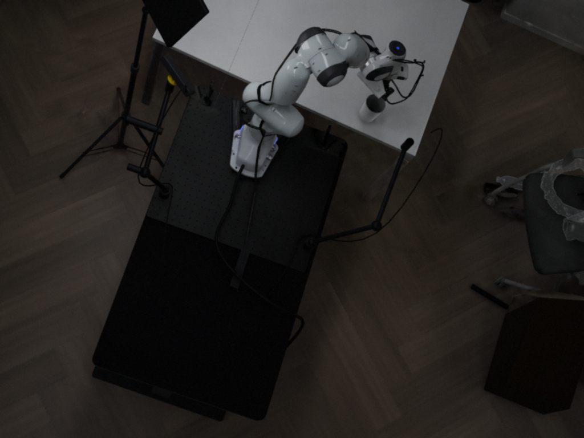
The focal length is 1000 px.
1. What distance is the point at (102, 281) from the camera at?
4.52 m
2. How far from the camera would you say the white cup at (377, 105) is?
4.18 m
3. Estimate the distance that separates the light stand at (132, 83) and the point at (70, 151).
0.81 m
